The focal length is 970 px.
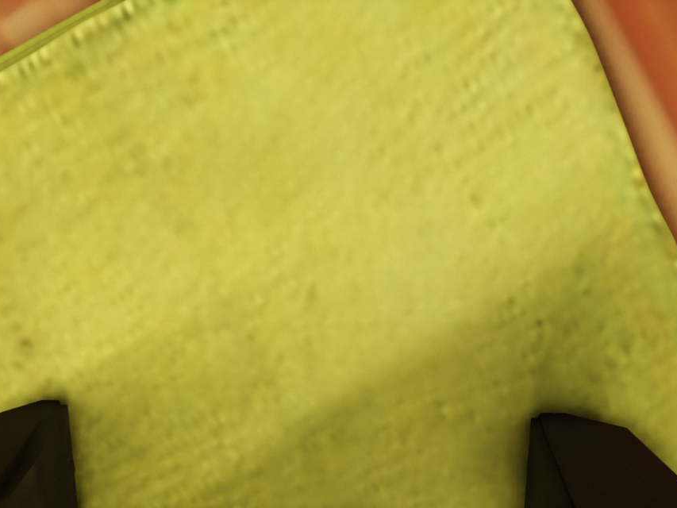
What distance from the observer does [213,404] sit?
0.11m

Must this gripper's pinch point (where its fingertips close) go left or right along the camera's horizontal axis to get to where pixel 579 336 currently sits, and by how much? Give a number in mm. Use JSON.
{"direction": "right", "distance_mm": 33}

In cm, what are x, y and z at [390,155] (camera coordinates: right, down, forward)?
(0.6, -1.1, 10.5)

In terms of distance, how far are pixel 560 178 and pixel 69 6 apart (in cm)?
5.7

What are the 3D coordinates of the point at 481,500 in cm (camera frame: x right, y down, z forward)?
(1.7, 3.0, 11.6)

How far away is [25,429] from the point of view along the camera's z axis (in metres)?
0.10

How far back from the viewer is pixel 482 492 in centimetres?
11.6

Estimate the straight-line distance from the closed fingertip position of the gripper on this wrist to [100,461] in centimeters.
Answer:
2.4

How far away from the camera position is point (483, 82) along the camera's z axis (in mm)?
103

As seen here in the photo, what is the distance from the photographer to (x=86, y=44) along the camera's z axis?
3.98 inches

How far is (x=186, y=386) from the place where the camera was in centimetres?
11.3

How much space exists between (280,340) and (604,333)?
37mm

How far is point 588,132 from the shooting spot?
0.10 m

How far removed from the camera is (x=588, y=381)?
11.2cm

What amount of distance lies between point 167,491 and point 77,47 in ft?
0.17

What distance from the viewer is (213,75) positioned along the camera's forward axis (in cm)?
10.2

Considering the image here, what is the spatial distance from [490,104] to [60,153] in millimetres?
47

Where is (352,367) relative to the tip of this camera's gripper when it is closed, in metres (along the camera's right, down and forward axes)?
(0.007, -0.014, -0.004)

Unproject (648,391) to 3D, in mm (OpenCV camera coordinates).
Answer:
(36, 16, 112)
